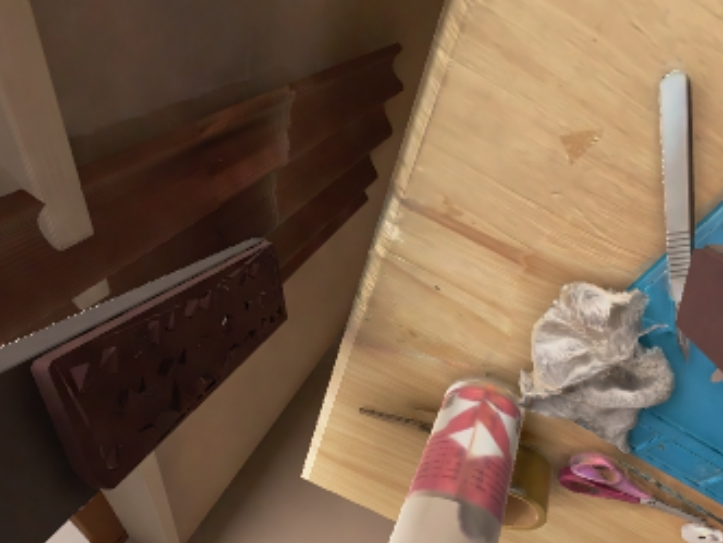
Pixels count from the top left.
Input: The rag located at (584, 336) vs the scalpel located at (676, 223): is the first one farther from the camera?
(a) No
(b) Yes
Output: b
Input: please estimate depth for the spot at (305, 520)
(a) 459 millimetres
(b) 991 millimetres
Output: b
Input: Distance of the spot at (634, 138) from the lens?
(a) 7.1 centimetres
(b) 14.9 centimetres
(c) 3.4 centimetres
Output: b
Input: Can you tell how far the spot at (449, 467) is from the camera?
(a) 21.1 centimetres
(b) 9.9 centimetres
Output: a
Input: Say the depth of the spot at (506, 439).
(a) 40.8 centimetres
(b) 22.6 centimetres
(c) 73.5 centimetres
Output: b
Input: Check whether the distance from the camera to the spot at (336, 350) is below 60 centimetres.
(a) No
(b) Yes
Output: a
